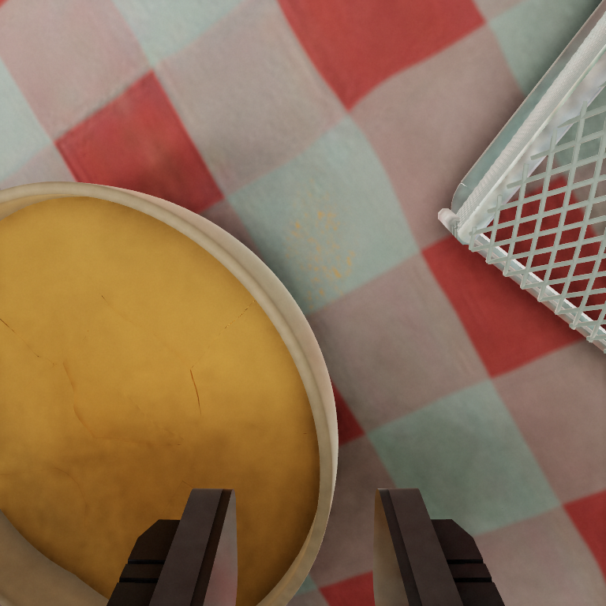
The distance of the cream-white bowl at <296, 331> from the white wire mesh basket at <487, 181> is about 5.6 centimeters.
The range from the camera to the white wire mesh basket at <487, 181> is 14.3 centimeters.
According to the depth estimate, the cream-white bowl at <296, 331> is 13.0 centimeters from the camera.
